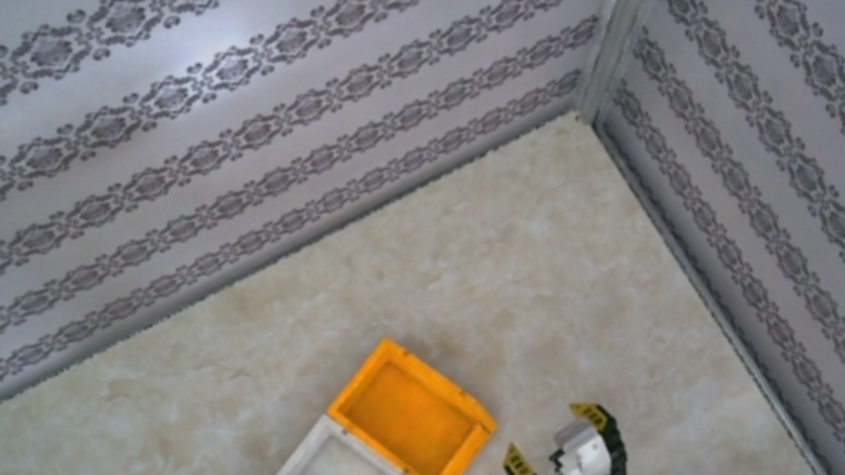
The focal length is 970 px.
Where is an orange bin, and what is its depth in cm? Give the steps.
Location: (435, 441)
Opposite edges: (357, 371), (470, 460)
Apparent size = sqrt((470 - 357)^2 + (460 - 371)^2) = 144 px
True size: about 18.2 cm
Depth = focal length * true size / apparent size = 970 * 18.2 / 144 = 122.6 cm
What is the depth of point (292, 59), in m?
0.912
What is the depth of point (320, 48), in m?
0.919
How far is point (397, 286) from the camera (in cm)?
131.4
